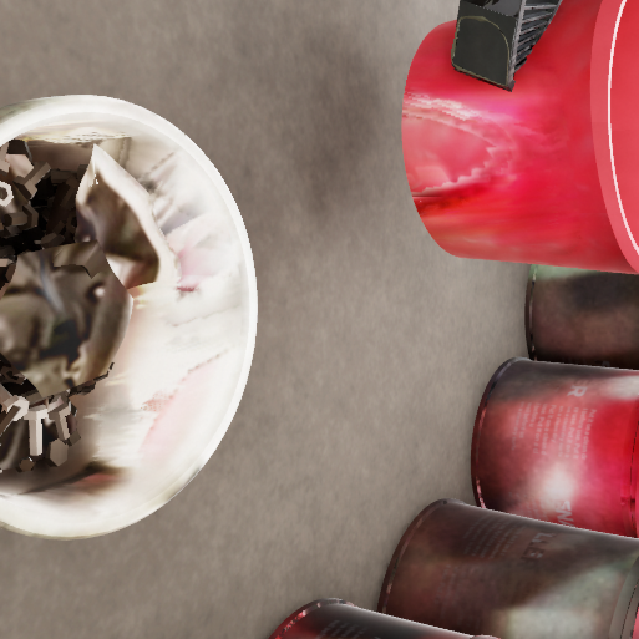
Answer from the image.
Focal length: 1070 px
The 3D distance between pixel (44,345) and pixel (528,461) comes to 34 centimetres.
Pixel (628,561) is at a depth of 46 centimetres.
Depth-wise, of pixel (460,523) and pixel (100,257), the nearer is pixel (100,257).
The z-distance from the camera to pixel (528,461) is 55 centimetres.
Comparing pixel (461,192) and pixel (123,482), the more distant object is pixel (461,192).
A string stretched from pixel (100,257) to pixel (123,482) would measure 6 centimetres.
A straight line from pixel (460,523) to pixel (628,561) would be 9 centimetres long.
The range from the camera to pixel (44,345) is 27 centimetres.
